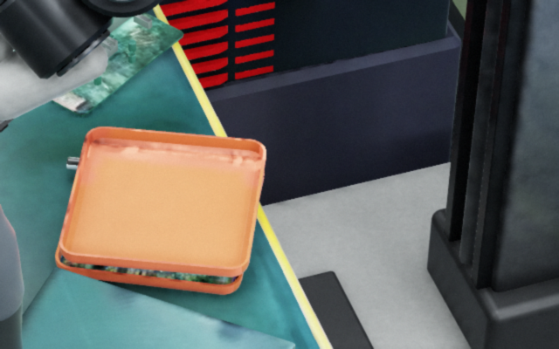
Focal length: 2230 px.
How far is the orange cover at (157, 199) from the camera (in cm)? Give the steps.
Real size ≈ 12.9 cm
Edges: (71, 192), (257, 209)
Apparent size = √((257 - 71)² + (209 - 192)²) = 187 px
Distance from the camera = focal length · real size / apparent size = 2230 · 12.9 / 187 = 153.8 cm
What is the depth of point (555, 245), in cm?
213.0
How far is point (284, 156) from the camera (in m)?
2.477
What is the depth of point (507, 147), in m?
2.026
